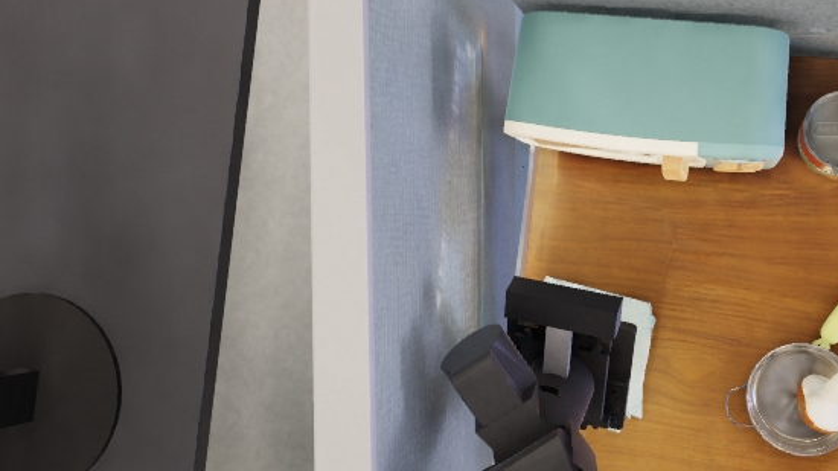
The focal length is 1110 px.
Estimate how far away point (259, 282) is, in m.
1.86
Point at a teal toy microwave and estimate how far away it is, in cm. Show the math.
Location: (706, 118)
Edge pixels: (510, 87), (786, 108)
Size in pixels = sqrt((786 - 510)^2 + (108 - 87)^2) = 277 px
True size ≈ 22.8 cm
Depth = focal length * true size / size in pixels = 1110 * 22.8 / 277 = 91.4 cm
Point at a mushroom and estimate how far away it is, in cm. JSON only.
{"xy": [832, 401], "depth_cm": 97.0}
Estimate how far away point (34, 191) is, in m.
1.14
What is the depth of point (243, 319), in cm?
185.8
